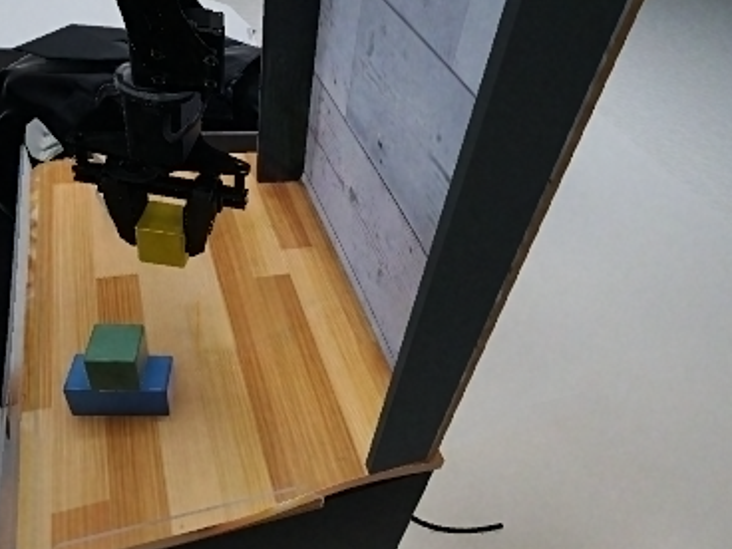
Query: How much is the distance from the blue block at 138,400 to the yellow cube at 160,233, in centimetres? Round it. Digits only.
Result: 11
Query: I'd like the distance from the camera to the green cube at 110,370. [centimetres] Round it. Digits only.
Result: 35
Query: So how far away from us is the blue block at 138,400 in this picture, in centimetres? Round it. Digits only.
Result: 38
